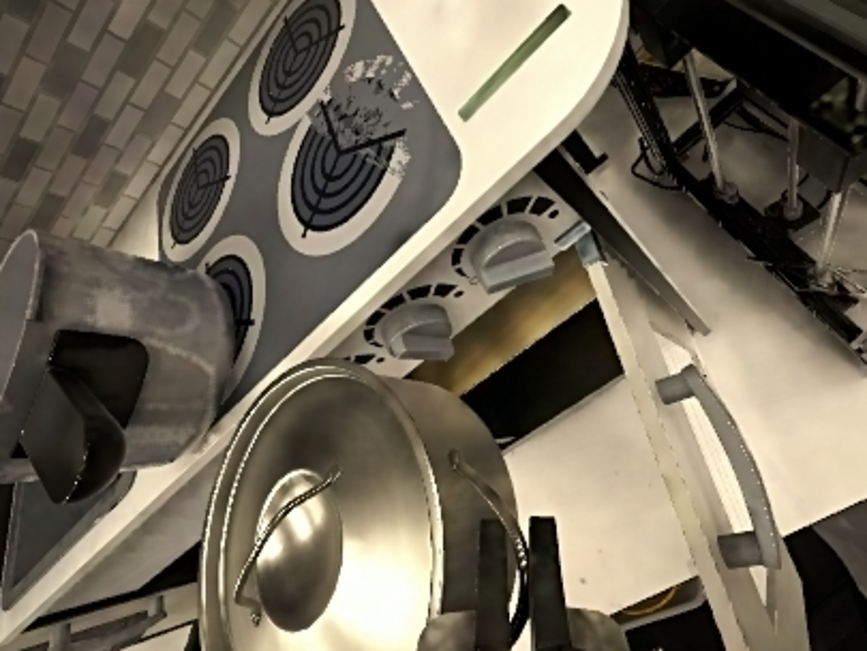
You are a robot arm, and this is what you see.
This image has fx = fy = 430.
**Question:** left/right + up/down from the gripper axis to the grey pot at <50, 337>
[metres] Reply in plain English.
**Answer:** 0.190 m left and 0.043 m up to line up with the grey pot at <50, 337>.

**Question:** Does the TCP fall short of the grey pot at <50, 337> after 0.04 m along its heading?
**Answer:** yes

